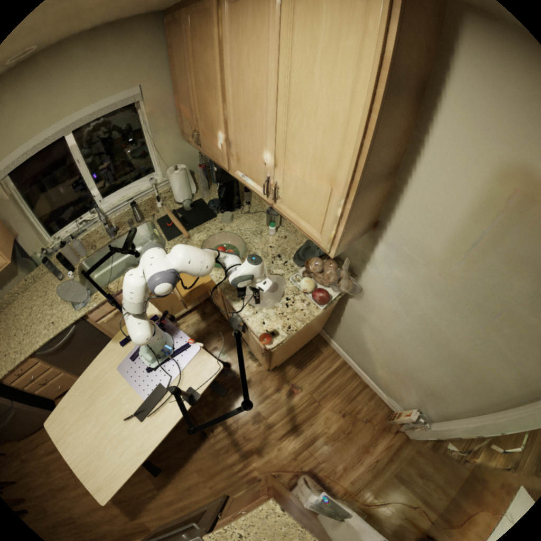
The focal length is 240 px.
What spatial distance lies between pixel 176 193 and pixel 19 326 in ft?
5.763

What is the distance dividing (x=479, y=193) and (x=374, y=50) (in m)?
0.574

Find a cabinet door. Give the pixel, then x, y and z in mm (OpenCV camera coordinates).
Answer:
(311, 146), at (134, -405, 717)

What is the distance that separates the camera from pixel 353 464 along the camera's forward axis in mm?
1508

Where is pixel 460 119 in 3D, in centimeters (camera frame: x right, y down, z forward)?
(60.4, -48.1, 49.6)

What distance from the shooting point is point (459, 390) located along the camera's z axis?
1020mm

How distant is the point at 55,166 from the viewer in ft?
3.580

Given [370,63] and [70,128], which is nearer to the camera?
[370,63]

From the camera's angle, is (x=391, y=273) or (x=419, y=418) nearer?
(x=391, y=273)

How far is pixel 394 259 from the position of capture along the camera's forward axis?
3.541 feet

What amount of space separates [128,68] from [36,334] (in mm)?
1930

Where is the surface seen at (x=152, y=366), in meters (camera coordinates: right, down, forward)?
(-0.642, 0.524, 1.150)

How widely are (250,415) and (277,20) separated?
7.818 feet

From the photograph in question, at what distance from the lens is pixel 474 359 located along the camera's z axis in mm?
866

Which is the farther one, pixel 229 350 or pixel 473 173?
pixel 229 350

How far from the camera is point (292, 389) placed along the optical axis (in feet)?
6.289

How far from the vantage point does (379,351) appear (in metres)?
1.562

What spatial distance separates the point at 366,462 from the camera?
1.510 metres

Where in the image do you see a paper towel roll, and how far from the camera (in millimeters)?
[184,178], 1705 millimeters
